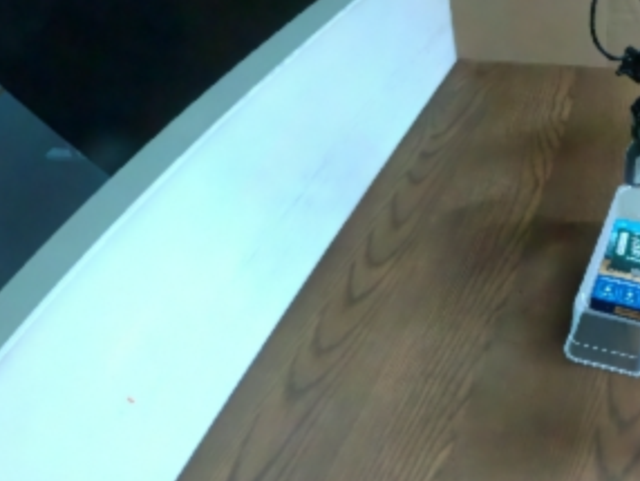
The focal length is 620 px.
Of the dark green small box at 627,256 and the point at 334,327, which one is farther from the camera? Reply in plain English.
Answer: The point at 334,327, it's more distant.
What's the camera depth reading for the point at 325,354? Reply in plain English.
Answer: Close to 962 mm.
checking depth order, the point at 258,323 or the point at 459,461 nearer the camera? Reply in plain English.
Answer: Going with the point at 459,461.
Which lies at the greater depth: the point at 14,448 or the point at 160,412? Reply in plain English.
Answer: The point at 160,412 is the more distant one.
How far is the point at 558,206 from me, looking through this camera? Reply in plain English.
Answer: It's 1081 mm away.
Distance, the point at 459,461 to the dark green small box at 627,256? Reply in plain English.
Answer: They're about 349 mm apart.
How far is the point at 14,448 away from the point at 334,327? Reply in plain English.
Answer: Close to 540 mm.
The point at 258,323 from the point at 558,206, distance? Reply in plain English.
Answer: roughly 574 mm
